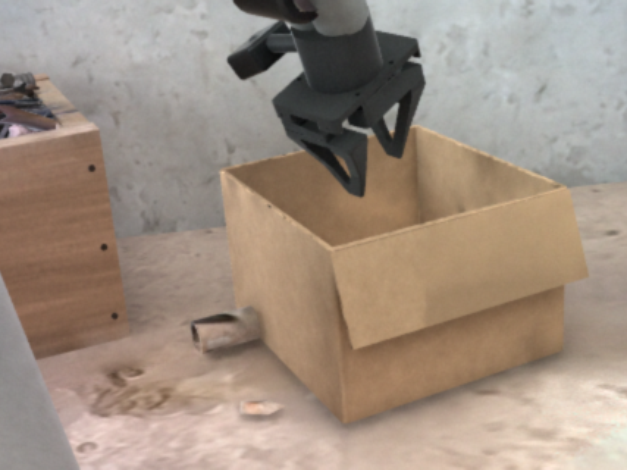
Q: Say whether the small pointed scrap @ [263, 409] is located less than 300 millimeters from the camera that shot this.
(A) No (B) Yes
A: (A) No
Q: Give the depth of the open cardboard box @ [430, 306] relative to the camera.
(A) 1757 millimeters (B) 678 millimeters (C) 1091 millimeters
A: (B) 678 millimeters
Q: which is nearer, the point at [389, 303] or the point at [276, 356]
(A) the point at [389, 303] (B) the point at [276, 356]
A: (A) the point at [389, 303]
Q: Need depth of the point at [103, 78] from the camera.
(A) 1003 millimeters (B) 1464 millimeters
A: (A) 1003 millimeters
